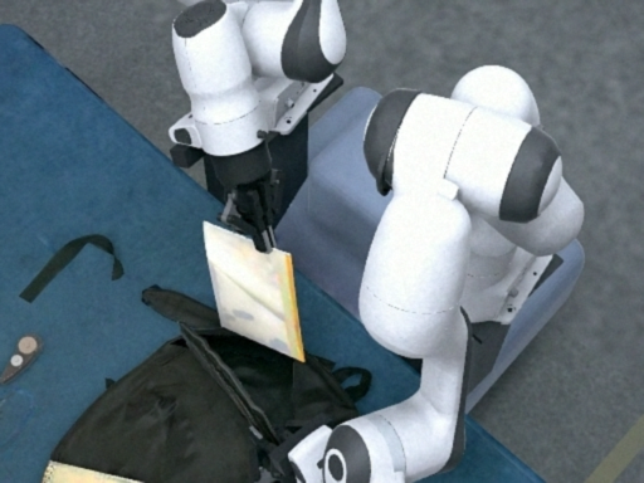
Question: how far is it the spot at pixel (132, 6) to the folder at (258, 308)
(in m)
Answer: 1.64 metres.

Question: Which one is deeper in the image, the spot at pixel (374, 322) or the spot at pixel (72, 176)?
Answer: The spot at pixel (72, 176).

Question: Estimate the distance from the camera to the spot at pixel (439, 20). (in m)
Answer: 3.10 metres.

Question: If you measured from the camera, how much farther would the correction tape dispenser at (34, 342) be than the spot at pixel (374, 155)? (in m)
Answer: 0.55 metres.

